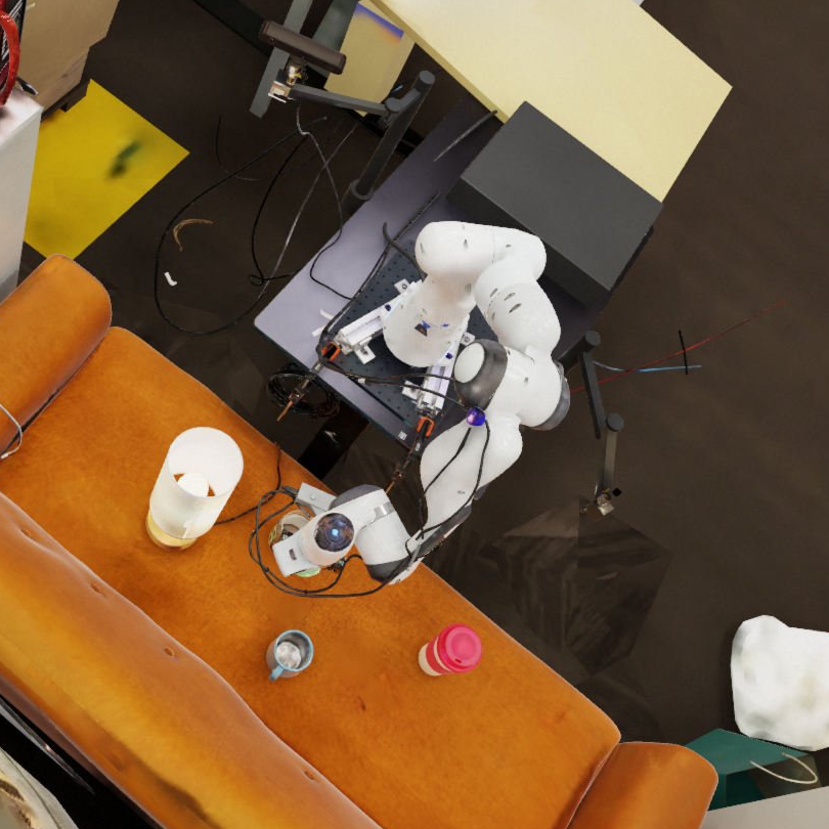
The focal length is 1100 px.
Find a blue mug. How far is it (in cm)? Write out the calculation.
Position in the image: (295, 646)
Opposite edges: (266, 659), (313, 648)
Size in pixels = √((313 − 266)² + (659 − 648)²) = 48 px
Actual size ≈ 10.4 cm
Distance = focal length × actual size / size in pixels = 1100 × 10.4 / 48 = 238.3 cm
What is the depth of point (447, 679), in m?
2.381
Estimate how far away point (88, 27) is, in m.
2.870
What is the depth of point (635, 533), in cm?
325.5
